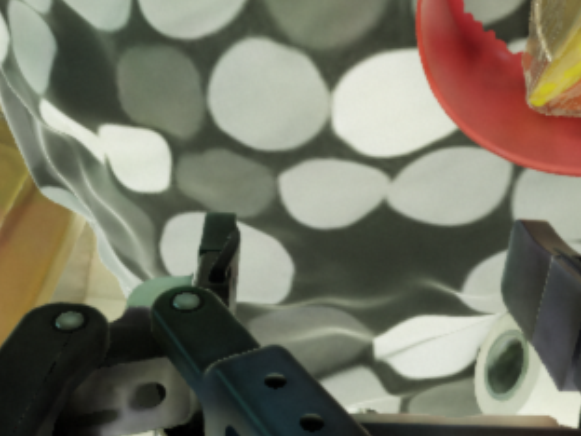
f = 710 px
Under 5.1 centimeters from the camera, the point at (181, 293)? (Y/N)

N

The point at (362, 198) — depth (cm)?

32.8

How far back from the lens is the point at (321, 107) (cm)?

28.2

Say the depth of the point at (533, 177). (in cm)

30.3

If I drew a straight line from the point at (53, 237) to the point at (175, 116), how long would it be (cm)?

109.6

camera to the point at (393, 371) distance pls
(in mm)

446

